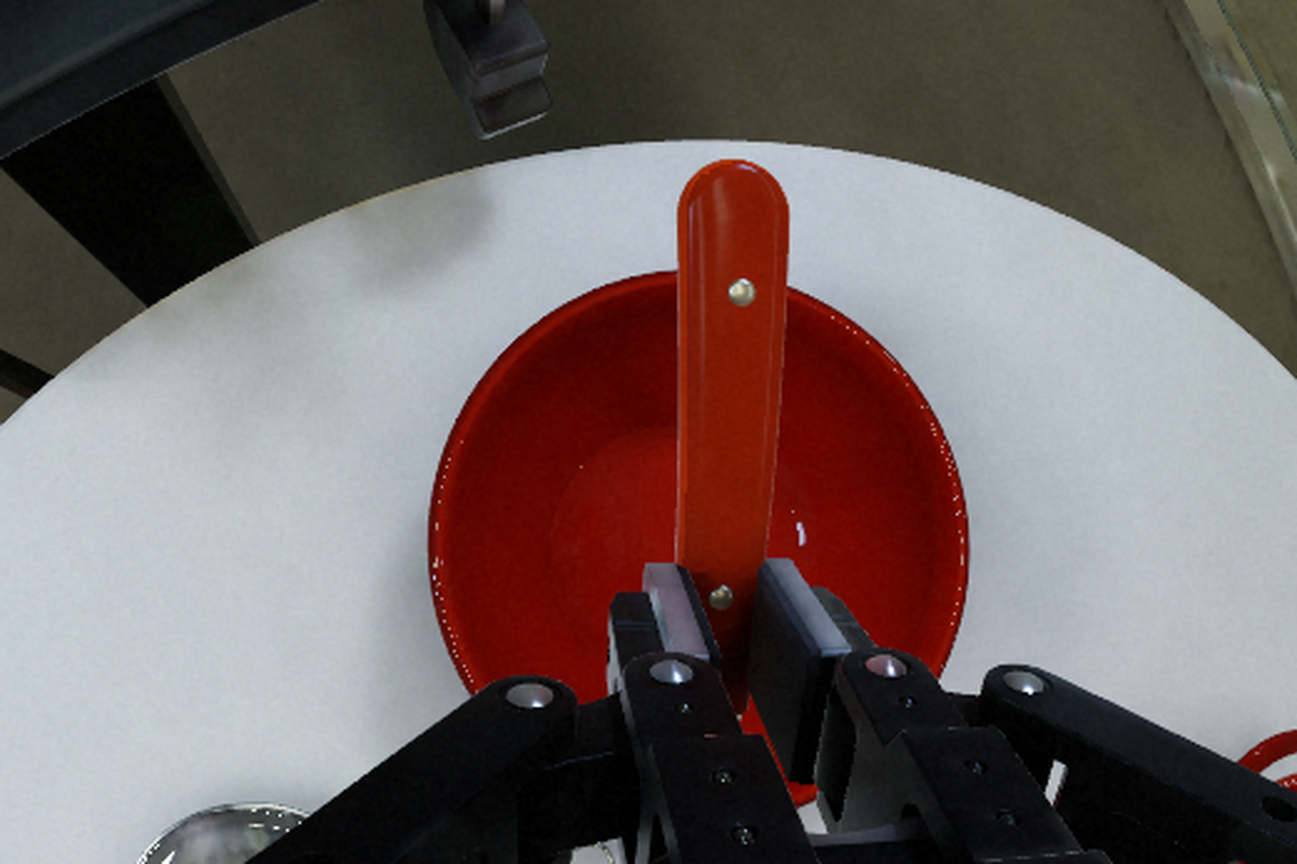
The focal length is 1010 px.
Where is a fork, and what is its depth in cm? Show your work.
Pixel: (728, 319)
Endpoints: (679, 439), (776, 439)
Apparent size = 776 − 679 = 97 px
Actual size ≈ 1.5 cm
Distance = focal length × actual size / apparent size = 1010 × 1.5 / 97 = 15.6 cm
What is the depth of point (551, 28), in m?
1.073
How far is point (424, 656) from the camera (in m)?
0.334
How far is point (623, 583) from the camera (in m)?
0.334
